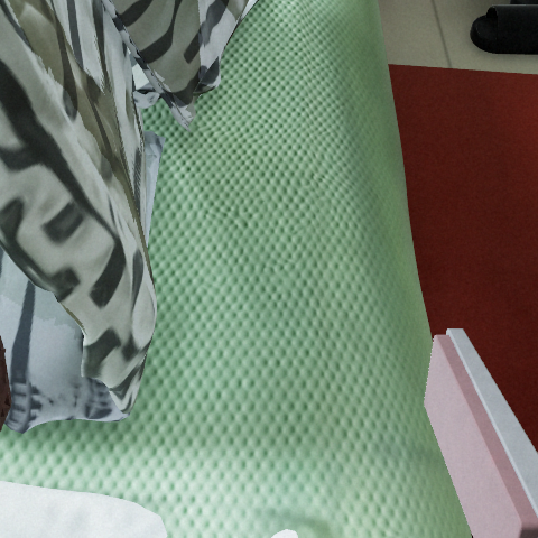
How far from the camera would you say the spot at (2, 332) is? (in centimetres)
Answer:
Approximately 32.9 cm.
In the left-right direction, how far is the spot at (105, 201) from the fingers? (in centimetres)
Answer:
It's 4.4 cm left.
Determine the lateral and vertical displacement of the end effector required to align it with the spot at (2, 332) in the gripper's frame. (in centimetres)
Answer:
The gripper should go 9.9 cm left and 8.2 cm down.
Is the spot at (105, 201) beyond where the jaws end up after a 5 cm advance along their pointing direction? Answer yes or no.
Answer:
yes
